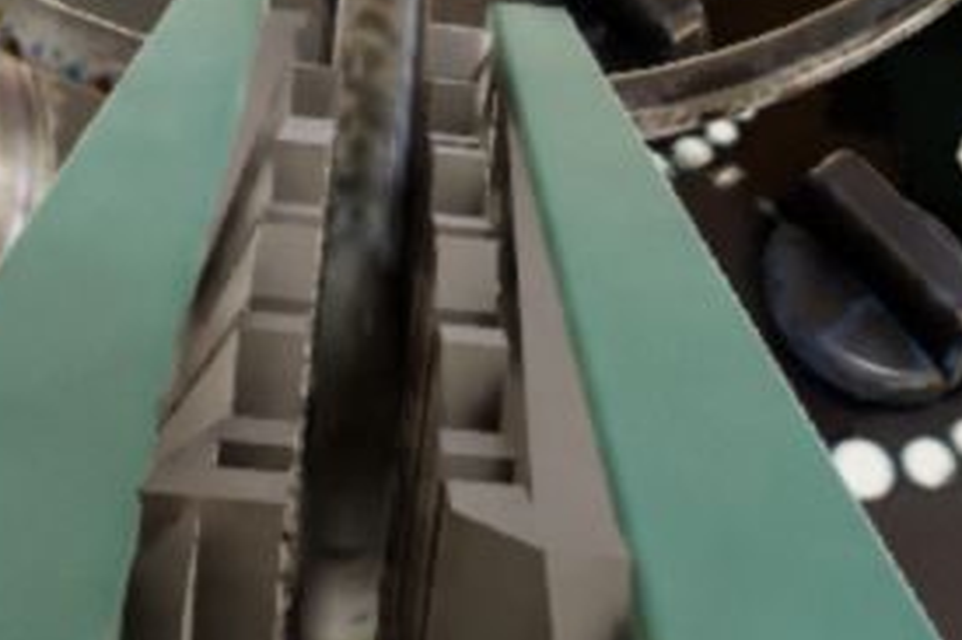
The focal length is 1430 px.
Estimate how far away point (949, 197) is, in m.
0.23
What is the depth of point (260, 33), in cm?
6.8
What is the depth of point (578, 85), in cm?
6.3
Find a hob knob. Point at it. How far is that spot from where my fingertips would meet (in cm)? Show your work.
Where the fingertips would meet: pixel (357, 209), depth: about 7.8 cm
Hob knob: pixel (851, 320), depth: about 20.5 cm
Forward = object depth - fingertip depth = 20.5 - 7.8 = 12.7 cm
Right of the fingertips: about 6.7 cm
Down from the fingertips: about 2.4 cm
Total distance = sqrt(forward^2 + right^2 + down^2) = sqrt(12.7^2 + 6.7^2 + 2.4^2) = 14.6 cm
